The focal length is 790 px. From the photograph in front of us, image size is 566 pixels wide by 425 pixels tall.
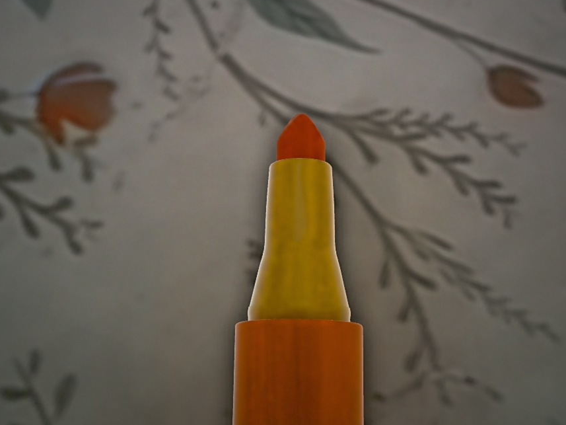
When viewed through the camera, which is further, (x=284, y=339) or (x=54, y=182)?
(x=54, y=182)

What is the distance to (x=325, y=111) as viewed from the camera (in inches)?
4.40

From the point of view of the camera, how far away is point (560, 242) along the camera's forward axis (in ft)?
0.35

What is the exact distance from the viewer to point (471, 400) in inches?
4.05

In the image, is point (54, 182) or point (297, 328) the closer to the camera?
point (297, 328)

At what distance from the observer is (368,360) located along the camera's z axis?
104 millimetres

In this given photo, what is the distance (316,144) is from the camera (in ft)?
0.31

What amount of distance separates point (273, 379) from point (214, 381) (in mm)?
21

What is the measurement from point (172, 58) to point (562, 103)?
5.6cm

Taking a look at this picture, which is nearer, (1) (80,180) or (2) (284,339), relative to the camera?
(2) (284,339)

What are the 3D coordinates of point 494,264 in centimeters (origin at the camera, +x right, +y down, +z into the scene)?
(2.8, 0.7, 10.6)

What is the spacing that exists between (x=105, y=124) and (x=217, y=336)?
1.34 inches

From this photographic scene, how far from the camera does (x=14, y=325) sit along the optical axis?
4.21 inches

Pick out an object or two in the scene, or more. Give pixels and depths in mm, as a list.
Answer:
- orange pen (286, 372): 85 mm

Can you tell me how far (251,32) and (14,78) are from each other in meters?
0.04

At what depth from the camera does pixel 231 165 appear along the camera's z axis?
0.11 metres

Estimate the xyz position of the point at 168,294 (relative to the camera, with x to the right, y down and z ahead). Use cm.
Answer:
(-1.5, 1.1, 10.7)

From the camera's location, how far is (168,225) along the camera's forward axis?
0.358ft
